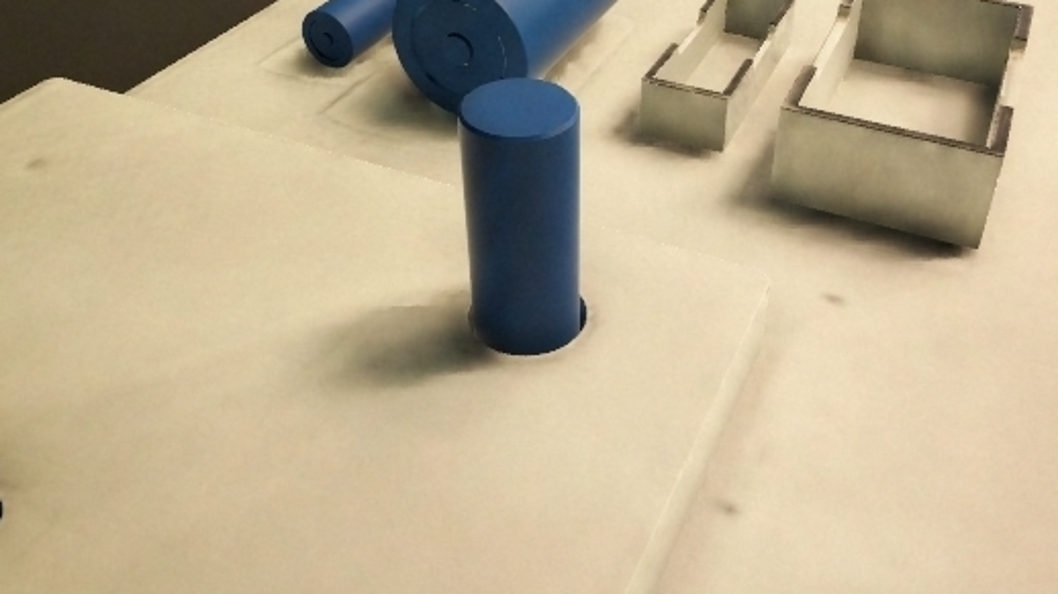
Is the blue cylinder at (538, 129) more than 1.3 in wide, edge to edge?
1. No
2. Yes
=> 1. No
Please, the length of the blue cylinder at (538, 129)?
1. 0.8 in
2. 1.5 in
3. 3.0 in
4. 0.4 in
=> 2. 1.5 in
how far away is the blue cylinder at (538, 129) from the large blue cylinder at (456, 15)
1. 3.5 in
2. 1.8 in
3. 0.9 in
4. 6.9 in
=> 1. 3.5 in
